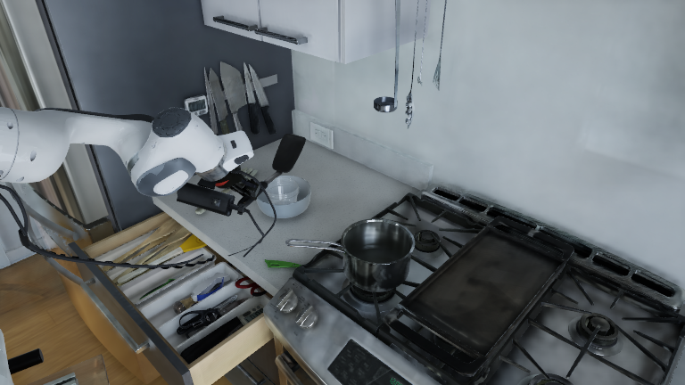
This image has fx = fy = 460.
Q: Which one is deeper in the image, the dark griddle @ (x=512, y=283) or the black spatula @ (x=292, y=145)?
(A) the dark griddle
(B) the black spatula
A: (B)
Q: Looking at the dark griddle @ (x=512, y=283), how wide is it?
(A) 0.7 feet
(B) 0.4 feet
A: (A)
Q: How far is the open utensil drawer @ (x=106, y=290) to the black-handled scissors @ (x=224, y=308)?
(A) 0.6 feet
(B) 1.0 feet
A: (B)
